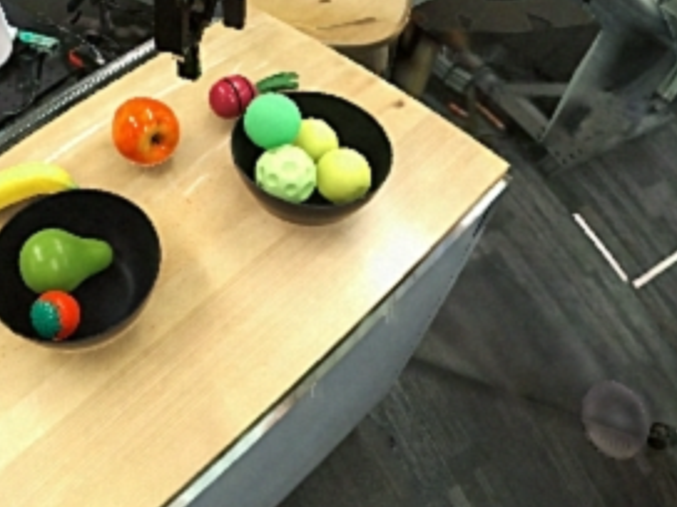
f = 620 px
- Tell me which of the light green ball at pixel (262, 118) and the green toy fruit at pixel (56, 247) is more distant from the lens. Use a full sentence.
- Ranking the light green ball at pixel (262, 118) and the green toy fruit at pixel (56, 247) by depth, the farther comes out as the light green ball.
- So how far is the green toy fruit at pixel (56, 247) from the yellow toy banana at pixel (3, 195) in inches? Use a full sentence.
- distance from the green toy fruit at pixel (56, 247) to the yellow toy banana at pixel (3, 195) is roughly 5.5 inches
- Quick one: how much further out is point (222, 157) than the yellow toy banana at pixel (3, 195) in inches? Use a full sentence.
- Subtracting the depth of the yellow toy banana at pixel (3, 195) from that of point (222, 157) gives 4.1 inches.
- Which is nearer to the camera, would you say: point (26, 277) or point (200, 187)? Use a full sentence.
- Between point (26, 277) and point (200, 187), the one more in the foreground is point (26, 277).
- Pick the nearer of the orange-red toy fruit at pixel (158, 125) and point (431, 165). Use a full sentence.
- Of the orange-red toy fruit at pixel (158, 125) and point (431, 165), the shallower in depth is the orange-red toy fruit at pixel (158, 125).
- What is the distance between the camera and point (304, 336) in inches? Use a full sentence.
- Point (304, 336) sits 23.1 inches from the camera.
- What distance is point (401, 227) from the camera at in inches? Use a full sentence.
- The z-distance from the camera to point (401, 227) is 26.8 inches.
